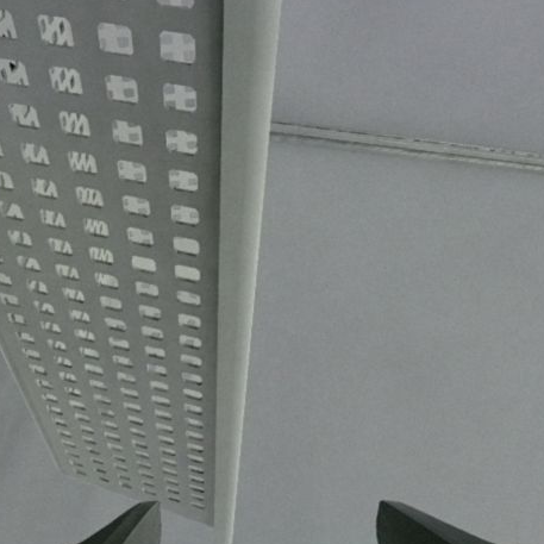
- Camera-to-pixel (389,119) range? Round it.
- 89 cm
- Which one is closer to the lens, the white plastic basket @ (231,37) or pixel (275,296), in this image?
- The white plastic basket @ (231,37)
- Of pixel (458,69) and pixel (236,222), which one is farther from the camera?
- Pixel (458,69)
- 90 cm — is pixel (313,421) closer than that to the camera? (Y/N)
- Y
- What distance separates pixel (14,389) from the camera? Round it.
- 49 cm
